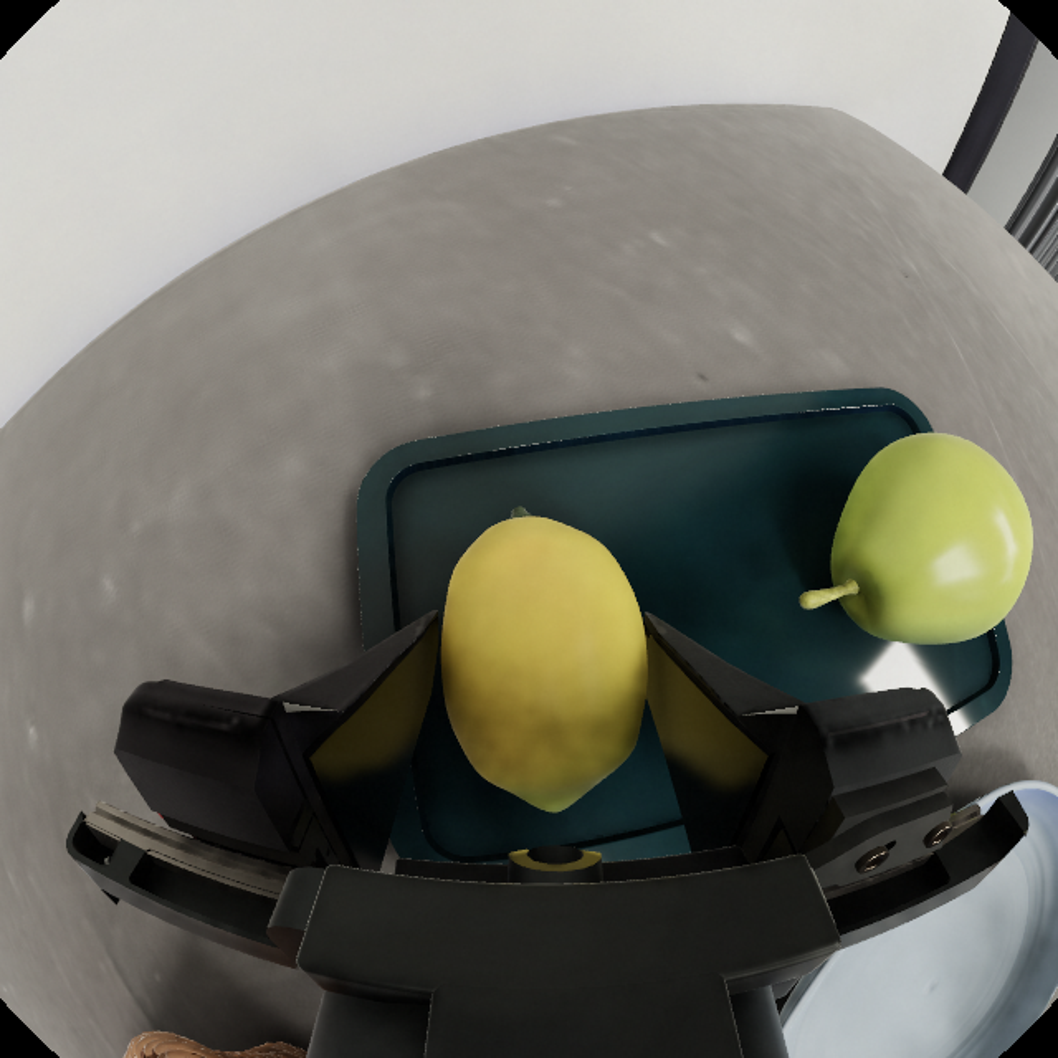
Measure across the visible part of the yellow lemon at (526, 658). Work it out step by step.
Physical size ~ 5.0 cm
Edges: (441, 658), (647, 658)
Apparent size = 647 - 441 = 206 px
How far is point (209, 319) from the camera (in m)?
0.233
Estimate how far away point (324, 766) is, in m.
0.068
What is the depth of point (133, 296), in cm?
24.5
